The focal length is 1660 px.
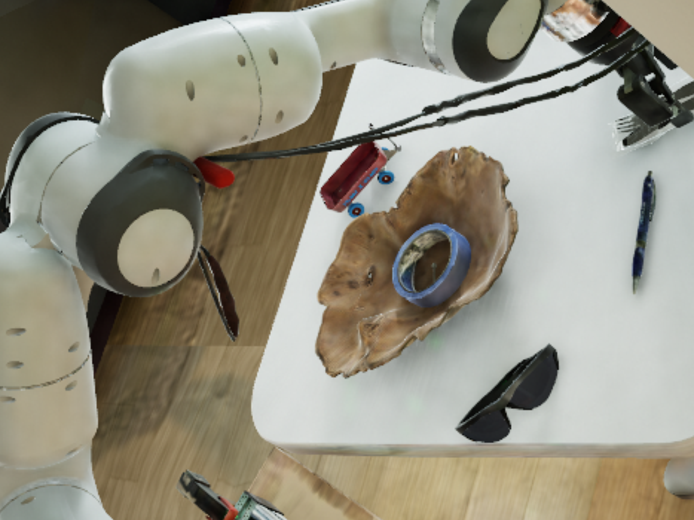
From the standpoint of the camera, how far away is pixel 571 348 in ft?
5.60

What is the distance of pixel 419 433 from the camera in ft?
5.97

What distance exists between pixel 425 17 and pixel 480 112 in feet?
0.65

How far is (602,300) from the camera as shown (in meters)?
1.71

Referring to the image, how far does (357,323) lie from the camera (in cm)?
193.7

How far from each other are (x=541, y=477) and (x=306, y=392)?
80.6cm

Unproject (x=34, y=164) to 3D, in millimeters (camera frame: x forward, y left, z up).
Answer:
(1390, 261, 80)

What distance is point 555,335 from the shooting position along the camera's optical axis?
1733 mm

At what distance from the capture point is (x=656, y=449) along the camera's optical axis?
5.180 feet

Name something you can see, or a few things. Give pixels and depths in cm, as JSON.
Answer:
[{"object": "blue pen", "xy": [636, 269], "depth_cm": 167.4}, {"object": "black sunglasses", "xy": [535, 384], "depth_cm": 168.6}, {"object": "blue tape roll", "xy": [456, 245], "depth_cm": 185.3}, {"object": "wavy-edged wooden container", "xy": [369, 339], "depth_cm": 188.0}, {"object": "red toy wagon", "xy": [335, 198], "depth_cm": 208.9}]

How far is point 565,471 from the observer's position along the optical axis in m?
2.66

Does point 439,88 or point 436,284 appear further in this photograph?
point 439,88

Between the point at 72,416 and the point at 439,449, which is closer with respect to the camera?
the point at 72,416

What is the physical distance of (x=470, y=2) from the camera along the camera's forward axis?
58.84 inches

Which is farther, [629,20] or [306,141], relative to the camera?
[306,141]

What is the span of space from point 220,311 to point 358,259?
1.901ft

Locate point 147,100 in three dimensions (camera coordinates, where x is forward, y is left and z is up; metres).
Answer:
(1.343, 0.161, 0.129)

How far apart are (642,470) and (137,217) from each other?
142.6 centimetres
